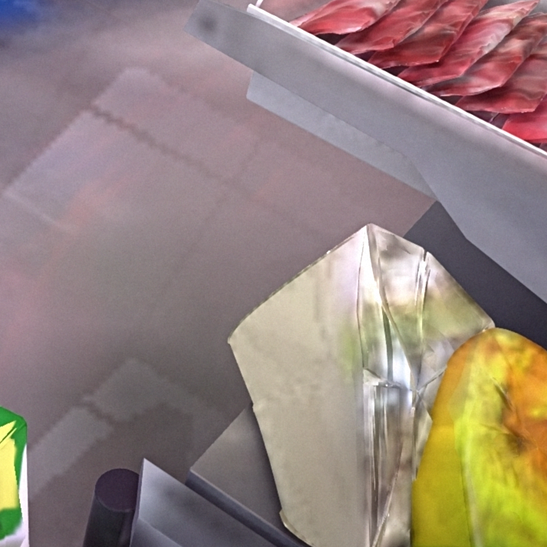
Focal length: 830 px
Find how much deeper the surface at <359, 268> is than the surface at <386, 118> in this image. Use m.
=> 0.072
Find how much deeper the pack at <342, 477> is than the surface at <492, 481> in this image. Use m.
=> 0.071
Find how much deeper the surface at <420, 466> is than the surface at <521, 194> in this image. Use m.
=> 0.071
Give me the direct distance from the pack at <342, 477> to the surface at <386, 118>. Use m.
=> 0.193
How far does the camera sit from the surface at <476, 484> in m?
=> 0.363
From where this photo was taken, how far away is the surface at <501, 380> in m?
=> 0.378
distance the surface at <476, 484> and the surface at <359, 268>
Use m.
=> 0.118
